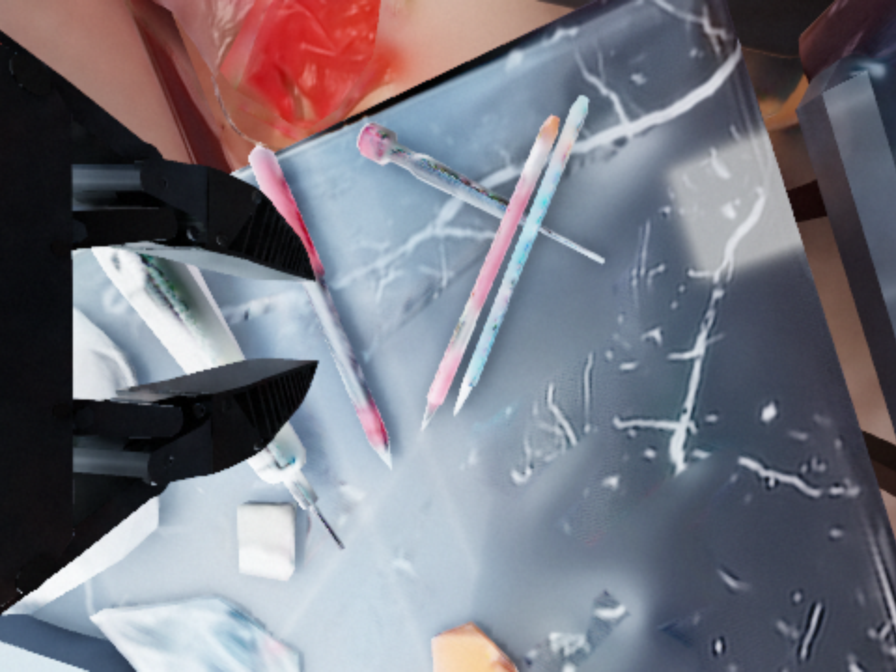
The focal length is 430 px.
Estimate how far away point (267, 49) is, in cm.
69.1
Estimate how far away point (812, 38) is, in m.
0.42
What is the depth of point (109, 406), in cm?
8.6
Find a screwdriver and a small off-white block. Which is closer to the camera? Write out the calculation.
Screwdriver: pixel (432, 172), depth ≈ 19.7 cm
Small off-white block: pixel (271, 549), depth ≈ 23.5 cm
Depths: 19.7 < 23.5
Closer to the camera: screwdriver
